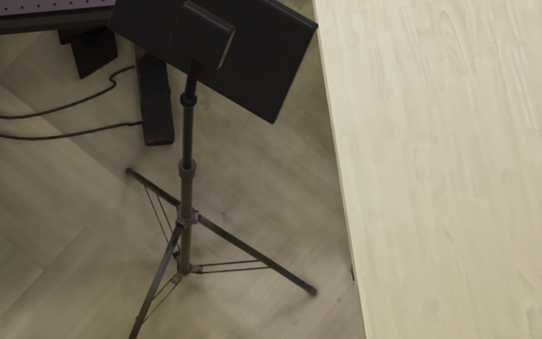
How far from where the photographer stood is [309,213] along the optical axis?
125.76 inches

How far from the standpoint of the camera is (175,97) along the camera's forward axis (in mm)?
3290

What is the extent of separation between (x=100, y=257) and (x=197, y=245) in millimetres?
227

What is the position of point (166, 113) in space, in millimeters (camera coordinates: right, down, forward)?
(-252, -135, 3235)

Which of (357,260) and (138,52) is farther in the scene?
(138,52)

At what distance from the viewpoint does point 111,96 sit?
3.28 meters

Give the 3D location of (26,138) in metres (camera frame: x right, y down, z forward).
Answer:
(-0.585, -0.074, 3.213)

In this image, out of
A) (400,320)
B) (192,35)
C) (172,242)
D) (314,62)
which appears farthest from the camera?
(314,62)

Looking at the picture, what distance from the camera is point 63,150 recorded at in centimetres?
321.9

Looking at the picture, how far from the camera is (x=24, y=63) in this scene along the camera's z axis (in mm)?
3300

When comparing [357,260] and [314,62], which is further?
[314,62]

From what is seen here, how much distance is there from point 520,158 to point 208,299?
90.1 centimetres

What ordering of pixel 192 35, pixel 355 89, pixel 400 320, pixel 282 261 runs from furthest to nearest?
pixel 282 261 → pixel 355 89 → pixel 400 320 → pixel 192 35

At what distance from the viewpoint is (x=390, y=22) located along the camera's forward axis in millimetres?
2614

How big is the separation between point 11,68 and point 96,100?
0.740 ft

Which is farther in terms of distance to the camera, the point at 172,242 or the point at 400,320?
the point at 172,242

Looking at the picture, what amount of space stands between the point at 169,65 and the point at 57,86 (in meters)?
0.28

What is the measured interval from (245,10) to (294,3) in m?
1.36

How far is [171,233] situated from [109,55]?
18.76 inches

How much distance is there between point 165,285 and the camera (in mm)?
3010

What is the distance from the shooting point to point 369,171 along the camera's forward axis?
249.1cm

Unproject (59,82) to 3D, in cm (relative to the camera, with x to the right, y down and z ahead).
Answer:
(-51.8, -21.3, 328.6)

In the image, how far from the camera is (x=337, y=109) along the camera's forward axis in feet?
8.32
